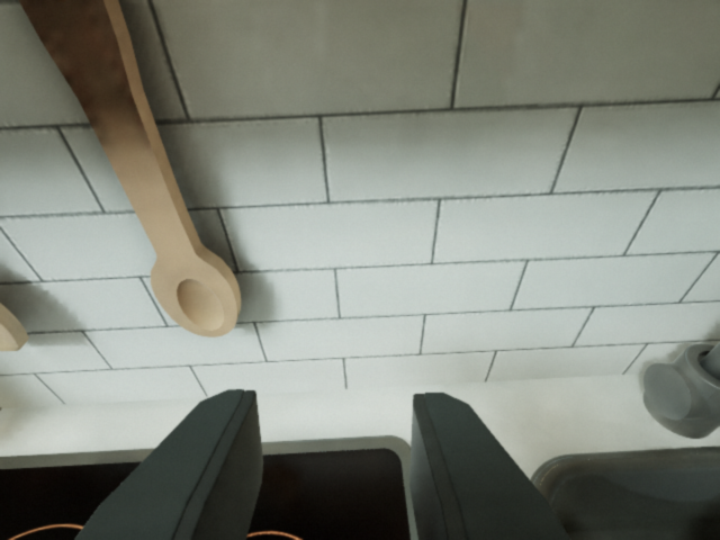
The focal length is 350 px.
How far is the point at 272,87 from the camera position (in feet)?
0.41

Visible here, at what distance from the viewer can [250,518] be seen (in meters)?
0.07

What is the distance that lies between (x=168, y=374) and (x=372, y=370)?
13.5 centimetres

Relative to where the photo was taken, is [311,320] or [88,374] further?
[88,374]

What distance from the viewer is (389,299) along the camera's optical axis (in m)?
0.20

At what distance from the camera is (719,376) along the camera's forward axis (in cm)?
19.2

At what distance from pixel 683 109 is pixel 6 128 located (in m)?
0.26

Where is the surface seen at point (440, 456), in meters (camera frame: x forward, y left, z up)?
(0.061, -0.014, -0.032)

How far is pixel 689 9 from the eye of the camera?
0.12 metres

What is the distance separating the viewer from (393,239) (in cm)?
16.9

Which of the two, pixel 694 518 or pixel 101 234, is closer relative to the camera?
pixel 101 234

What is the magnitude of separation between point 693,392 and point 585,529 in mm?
109

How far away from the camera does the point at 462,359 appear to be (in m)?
0.23

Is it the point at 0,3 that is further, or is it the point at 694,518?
the point at 694,518

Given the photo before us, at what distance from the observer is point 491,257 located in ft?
0.58

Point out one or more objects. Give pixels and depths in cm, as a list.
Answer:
- wooden spoon (176, 278): 15.4 cm
- faucet (682, 408): 20.2 cm

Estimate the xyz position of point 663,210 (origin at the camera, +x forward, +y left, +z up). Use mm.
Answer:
(164, -141, 27)

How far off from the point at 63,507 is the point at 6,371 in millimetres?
94
